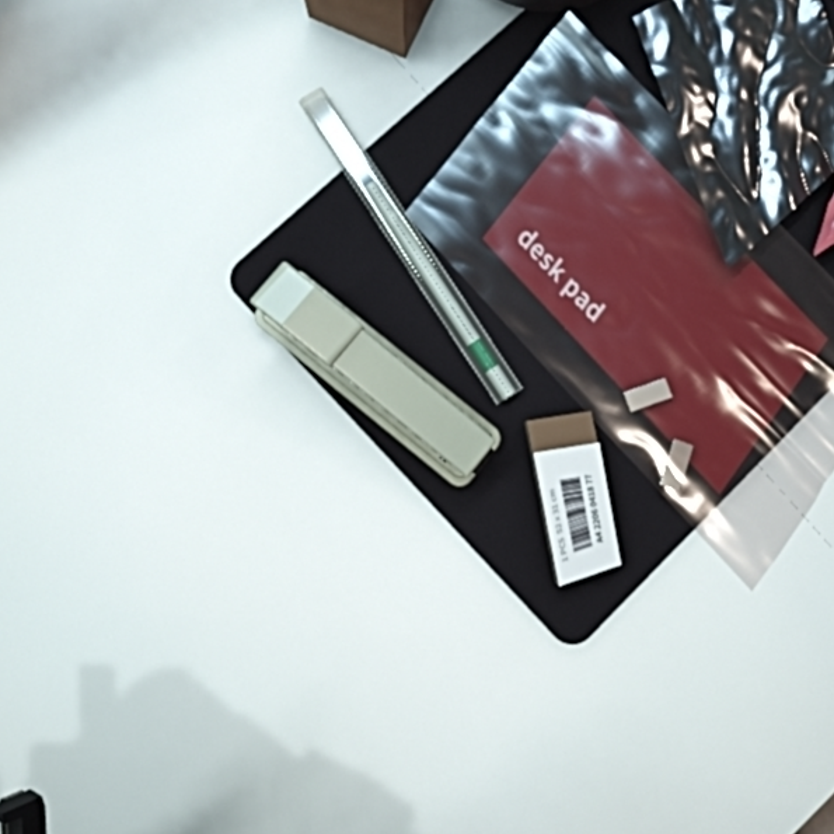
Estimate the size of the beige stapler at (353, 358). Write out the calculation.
Physical span ≈ 14.9 cm
Edge pixels: (263, 284), (484, 465)
Span in pixels = √((484 - 263)² + (465 - 284)²) = 286 px
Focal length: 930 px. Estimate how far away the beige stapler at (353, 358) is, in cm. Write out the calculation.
Distance = focal length · physical span / span in pixels = 930 · 14.9 / 286 = 48.5 cm
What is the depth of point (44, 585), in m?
0.509
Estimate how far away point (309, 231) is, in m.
0.545
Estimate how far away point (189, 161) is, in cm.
55.0
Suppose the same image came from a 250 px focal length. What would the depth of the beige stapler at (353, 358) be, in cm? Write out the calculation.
Distance = focal length · physical span / span in pixels = 250 · 14.9 / 286 = 13.0 cm
